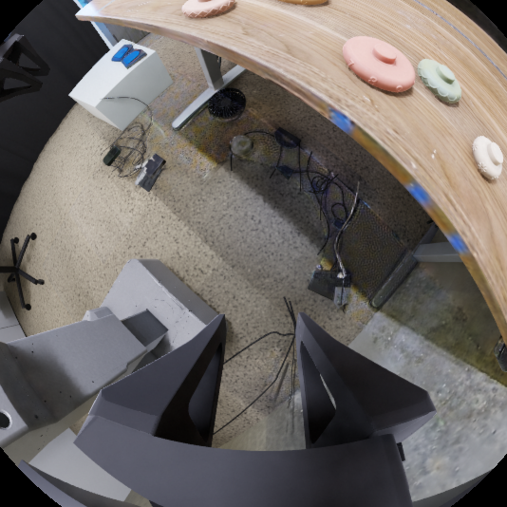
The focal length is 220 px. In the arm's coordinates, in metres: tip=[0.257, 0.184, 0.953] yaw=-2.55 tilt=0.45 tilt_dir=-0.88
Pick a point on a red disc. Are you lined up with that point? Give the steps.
Red disc: pixel (370, 57)
Spot straight below the gripper: (269, 264)
Error right in the image ≈ 0.105 m
Error up in the image ≈ 0.234 m
Image right, in the arm's axes = (cos(yaw), sin(yaw)) = (cos(-2.55), sin(-2.55)) = (-0.830, -0.558)
Image up, in the arm's axes = (-sin(yaw), cos(yaw)) = (0.558, -0.830)
Move = error right × image right + error up × image up = 0.105 × (-0.830, -0.558) + 0.234 × (0.558, -0.830) = (0.043, -0.253) m
Goal = tip + move = (0.257, 0.184) + (0.043, -0.253) = (0.300, -0.069) m
Length of the move = √(0.043² + (-0.253)²) = 0.257 m
Lined up (within 0.02 m)? 0.257 ≥ 0.02, so no
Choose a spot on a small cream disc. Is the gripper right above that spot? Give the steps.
Small cream disc: pixel (489, 156)
Spot straight below the gripper: (269, 264)
Error right in the image ≈ 0.246 m
Error up in the image ≈ 0.144 m
Image right, in the arm's axes = (cos(yaw), sin(yaw)) = (cos(-2.55), sin(-2.55)) = (-0.830, -0.558)
Image up, in the arm's axes = (-sin(yaw), cos(yaw)) = (0.558, -0.830)
Move = error right × image right + error up × image up = 0.246 × (-0.830, -0.558) + 0.144 × (0.558, -0.830) = (-0.124, -0.257) m
Goal = tip + move = (0.257, 0.184) + (-0.124, -0.257) = (0.133, -0.073) m
Length of the move = √((-0.124)² + (-0.257)²) = 0.285 m
Lined up (within 0.02 m)? 0.285 ≥ 0.02, so no
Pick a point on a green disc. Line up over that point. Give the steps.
Green disc: pixel (448, 90)
Spot straight below the gripper: (269, 264)
Error right in the image ≈ 0.209 m
Error up in the image ≈ 0.223 m
Image right, in the arm's axes = (cos(yaw), sin(yaw)) = (cos(-2.55), sin(-2.55)) = (-0.830, -0.558)
Image up, in the arm's axes = (-sin(yaw), cos(yaw)) = (0.558, -0.830)
Move = error right × image right + error up × image up = 0.209 × (-0.830, -0.558) + 0.223 × (0.558, -0.830) = (-0.049, -0.302) m
Goal = tip + move = (0.257, 0.184) + (-0.049, -0.302) = (0.208, -0.118) m
Length of the move = √((-0.049)² + (-0.302)²) = 0.306 m
Lined up already (within 0.02 m)? 0.306 ≥ 0.02, so no
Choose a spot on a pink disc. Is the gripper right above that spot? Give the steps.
Pink disc: pixel (197, 5)
Spot straight below the gripper: (269, 264)
Error right in the image ≈ -0.092 m
Error up in the image ≈ 0.364 m
Image right, in the arm's axes = (cos(yaw), sin(yaw)) = (cos(-2.55), sin(-2.55)) = (-0.830, -0.558)
Image up, in the arm's axes = (-sin(yaw), cos(yaw)) = (0.558, -0.830)
Move = error right × image right + error up × image up = -0.092 × (-0.830, -0.558) + 0.364 × (0.558, -0.830) = (0.279, -0.251) m
Goal = tip + move = (0.257, 0.184) + (0.279, -0.251) = (0.536, -0.067) m
Length of the move = √(0.279² + (-0.251)²) = 0.375 m
Lined up (within 0.02 m)? 0.375 ≥ 0.02, so no
